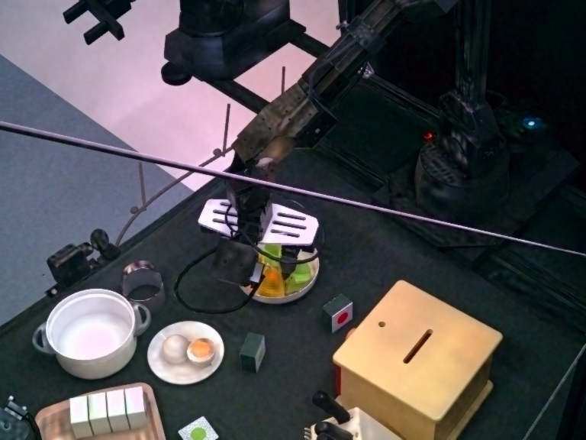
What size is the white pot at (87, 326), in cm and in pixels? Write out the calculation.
Physical span: about 12.0 cm
Edge pixels: (68, 372), (112, 291)
Span in pixels = sqrt((112 - 68)^2 + (372 - 291)^2) = 92 px
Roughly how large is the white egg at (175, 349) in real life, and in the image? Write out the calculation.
Physical span: about 3.9 cm
Edge pixels: (175, 334), (175, 364)
Span in pixels = 364 - 334 = 30 px
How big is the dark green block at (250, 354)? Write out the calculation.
Physical span: about 5.0 cm
Edge pixels: (245, 370), (259, 334)
Span in pixels = sqrt((259 - 245)^2 + (370 - 334)^2) = 39 px
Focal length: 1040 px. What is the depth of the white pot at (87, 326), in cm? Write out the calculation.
Distance = focal length * physical span / span in pixels = 1040 * 12.0 / 92 = 135.7 cm
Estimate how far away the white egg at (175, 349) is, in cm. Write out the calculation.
Distance = focal length * physical span / span in pixels = 1040 * 3.9 / 30 = 135.2 cm
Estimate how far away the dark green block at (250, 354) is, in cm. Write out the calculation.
Distance = focal length * physical span / span in pixels = 1040 * 5.0 / 39 = 133.3 cm
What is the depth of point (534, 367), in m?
1.340
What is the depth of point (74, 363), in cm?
130.7
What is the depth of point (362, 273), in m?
1.455
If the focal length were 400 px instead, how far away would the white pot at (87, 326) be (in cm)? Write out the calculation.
Distance = focal length * physical span / span in pixels = 400 * 12.0 / 92 = 52.2 cm
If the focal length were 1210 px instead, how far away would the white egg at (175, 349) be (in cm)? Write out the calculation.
Distance = focal length * physical span / span in pixels = 1210 * 3.9 / 30 = 157.3 cm
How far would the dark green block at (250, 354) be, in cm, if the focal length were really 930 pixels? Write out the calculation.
Distance = focal length * physical span / span in pixels = 930 * 5.0 / 39 = 119.2 cm
